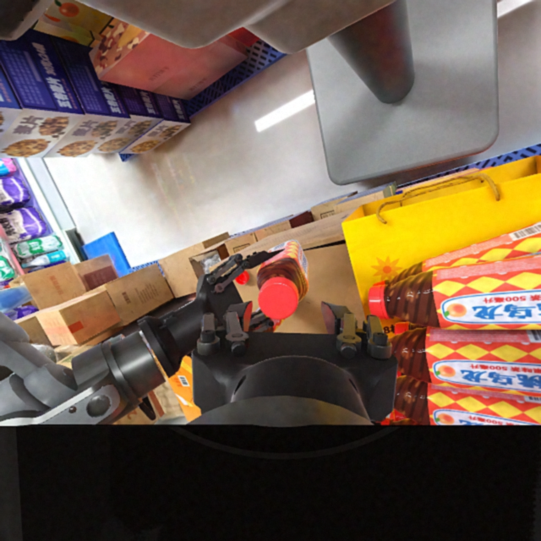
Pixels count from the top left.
[request] Which has more distance from the camera: point column 348, row 2 or the stacked tea bottle at column 478, row 300?
[reply] Point column 348, row 2
[request] Which has more distance from the camera: point column 91, row 369 or the small brown carton at column 59, row 318?
[reply] The small brown carton at column 59, row 318
[request] Which has more distance from the camera: the red capped tea bottle at column 297, row 270 or point column 149, row 150?
[reply] Point column 149, row 150
[request] Which has more distance from the camera: point column 145, row 477 or point column 406, row 379?
[reply] Point column 406, row 379
[request] Which has more distance from the camera: point column 136, row 118 or point column 455, row 401?
[reply] Point column 136, row 118
[request] How much distance lies between point column 145, row 477 and the red capped tea bottle at column 297, row 270, point to point?
[reply] Around 291 millimeters
